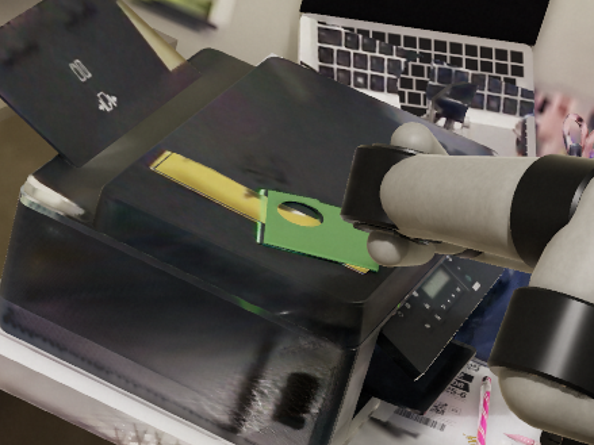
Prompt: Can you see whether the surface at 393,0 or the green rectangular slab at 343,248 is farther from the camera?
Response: The surface at 393,0

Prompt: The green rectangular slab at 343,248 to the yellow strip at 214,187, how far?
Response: 14 centimetres

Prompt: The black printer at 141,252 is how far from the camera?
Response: 233 centimetres

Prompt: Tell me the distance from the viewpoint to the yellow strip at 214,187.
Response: 238 centimetres

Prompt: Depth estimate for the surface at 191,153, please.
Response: 243 centimetres

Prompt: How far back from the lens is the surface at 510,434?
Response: 250 centimetres

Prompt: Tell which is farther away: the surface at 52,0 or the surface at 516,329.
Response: The surface at 52,0

